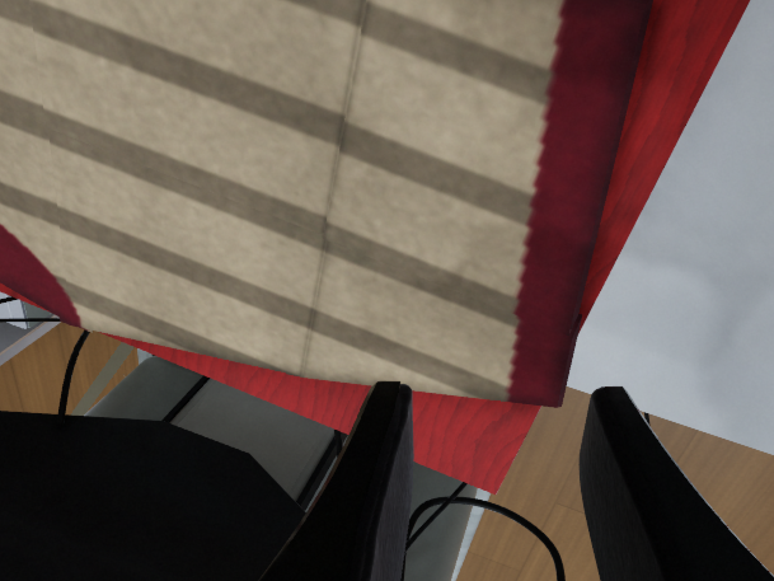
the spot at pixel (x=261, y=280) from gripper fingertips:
0.08 m.
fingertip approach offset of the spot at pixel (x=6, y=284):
0.08 m.
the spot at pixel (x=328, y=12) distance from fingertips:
0.09 m.
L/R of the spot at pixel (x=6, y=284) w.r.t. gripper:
Left.
